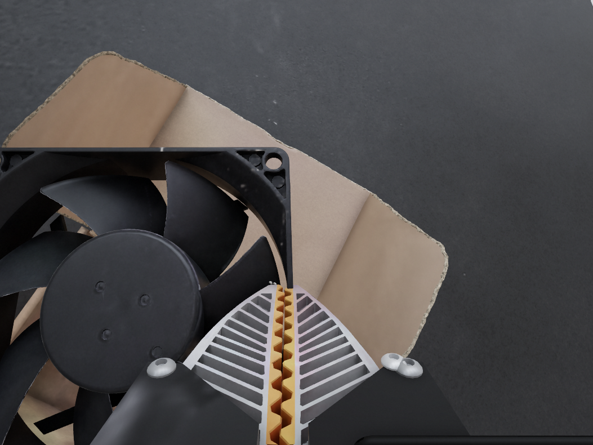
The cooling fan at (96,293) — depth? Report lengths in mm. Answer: 100 millimeters
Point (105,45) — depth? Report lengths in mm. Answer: 367 millimeters
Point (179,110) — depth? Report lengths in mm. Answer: 266 millimeters
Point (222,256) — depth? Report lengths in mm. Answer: 119 millimeters
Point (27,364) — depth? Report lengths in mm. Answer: 101 millimeters
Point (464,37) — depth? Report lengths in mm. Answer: 522 millimeters
